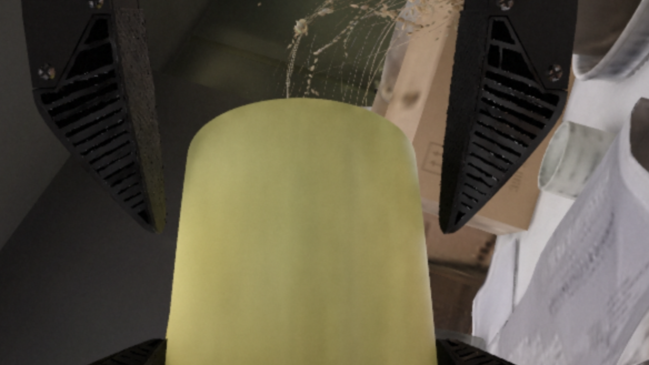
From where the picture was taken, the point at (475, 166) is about 167 millimetres away.
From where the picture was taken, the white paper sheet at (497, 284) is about 888 millimetres away.
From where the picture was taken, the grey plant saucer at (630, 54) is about 579 millimetres away.
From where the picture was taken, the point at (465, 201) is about 167 millimetres away.
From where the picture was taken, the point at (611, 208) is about 463 millimetres away.
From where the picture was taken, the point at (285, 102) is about 153 millimetres away.
